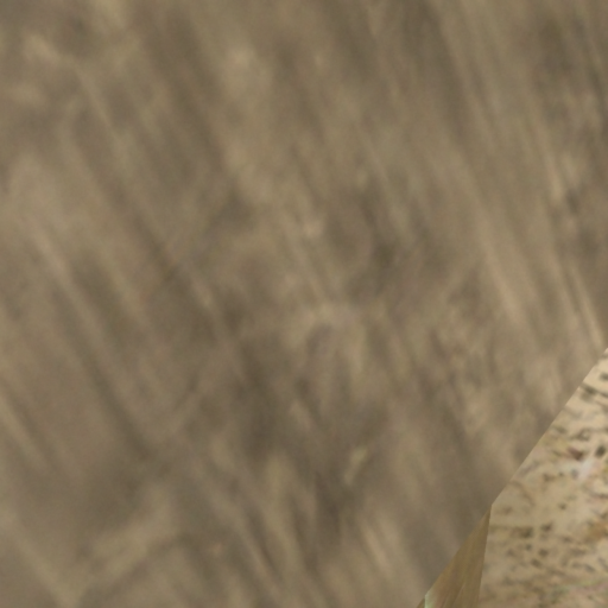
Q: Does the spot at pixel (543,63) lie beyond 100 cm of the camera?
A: No.
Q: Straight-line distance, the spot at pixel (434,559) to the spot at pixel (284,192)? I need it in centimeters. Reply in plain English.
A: Straight line: 12.6 cm.
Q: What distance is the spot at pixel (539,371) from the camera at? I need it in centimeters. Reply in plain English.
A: Depth: 57.8 cm.
